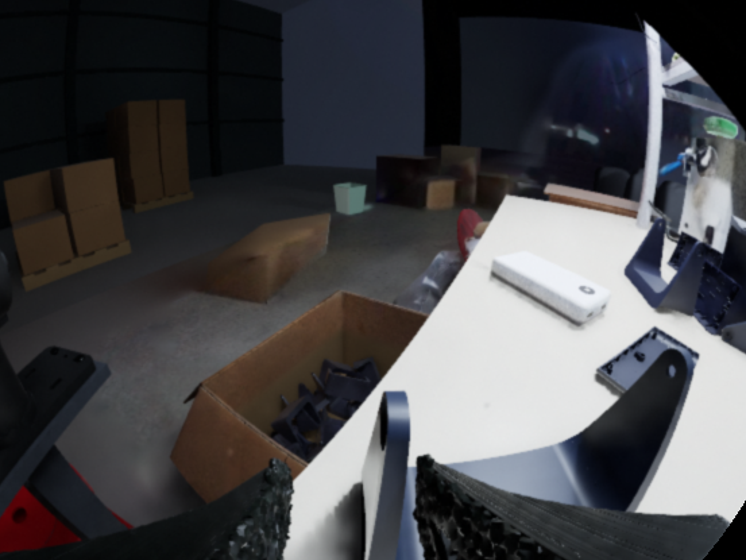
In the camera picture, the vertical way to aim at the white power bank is up.
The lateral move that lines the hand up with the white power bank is 9 inches to the right.
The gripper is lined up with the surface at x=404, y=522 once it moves 1 inch to the right and 2 inches down.
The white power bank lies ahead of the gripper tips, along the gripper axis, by 9 inches.
